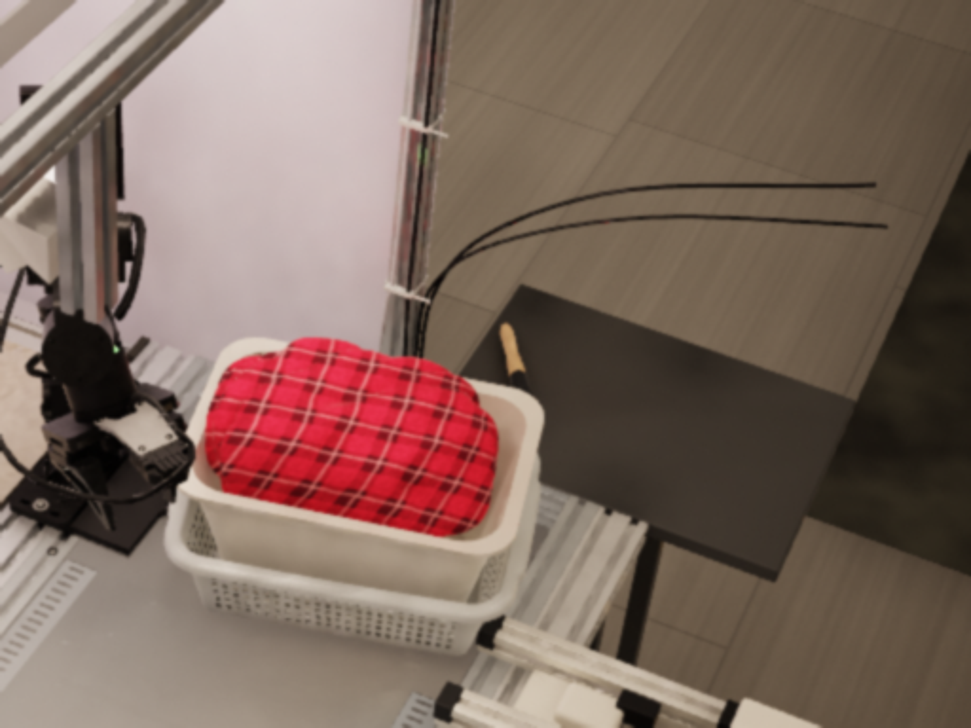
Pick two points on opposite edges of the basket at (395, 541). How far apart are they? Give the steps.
True size ≈ 27.8 cm
Edge pixels: (330, 632), (381, 354)
Size in the image = √((381 - 330)² + (632 - 354)²) = 283 px
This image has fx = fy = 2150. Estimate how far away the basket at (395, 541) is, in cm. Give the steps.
Distance = focal length × true size / size in the image = 2150 × 27.8 / 283 = 211.2 cm
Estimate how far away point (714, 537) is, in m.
2.279
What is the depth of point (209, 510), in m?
2.033
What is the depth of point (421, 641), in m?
2.095
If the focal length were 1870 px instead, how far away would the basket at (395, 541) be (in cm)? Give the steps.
Distance = focal length × true size / size in the image = 1870 × 27.8 / 283 = 183.7 cm
